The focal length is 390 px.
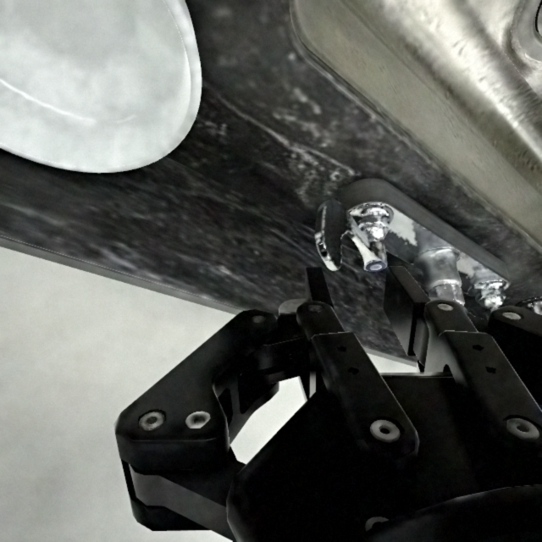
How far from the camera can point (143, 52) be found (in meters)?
0.208

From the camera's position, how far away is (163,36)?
195mm

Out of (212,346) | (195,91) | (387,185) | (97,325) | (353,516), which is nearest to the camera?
(353,516)

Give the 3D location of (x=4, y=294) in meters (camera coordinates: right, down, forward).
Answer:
(-0.135, 0.012, 0.199)

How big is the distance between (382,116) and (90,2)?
180 millimetres

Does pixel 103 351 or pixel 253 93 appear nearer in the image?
pixel 103 351

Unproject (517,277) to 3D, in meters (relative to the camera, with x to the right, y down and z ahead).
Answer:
(0.284, 0.007, 0.453)

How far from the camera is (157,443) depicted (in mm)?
78

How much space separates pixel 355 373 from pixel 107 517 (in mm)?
170

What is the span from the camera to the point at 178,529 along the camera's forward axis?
87 mm

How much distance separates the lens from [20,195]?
21.2 centimetres

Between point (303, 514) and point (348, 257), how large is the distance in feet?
1.101

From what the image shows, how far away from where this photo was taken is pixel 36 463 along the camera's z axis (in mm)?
181

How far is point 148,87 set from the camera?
21.9 cm

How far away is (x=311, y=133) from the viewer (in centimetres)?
26.9

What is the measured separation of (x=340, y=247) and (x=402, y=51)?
22.5cm

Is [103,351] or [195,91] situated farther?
[103,351]

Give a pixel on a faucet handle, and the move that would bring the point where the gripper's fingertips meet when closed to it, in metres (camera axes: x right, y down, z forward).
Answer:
(330, 246), offset (-0.004, -0.021, 0.038)
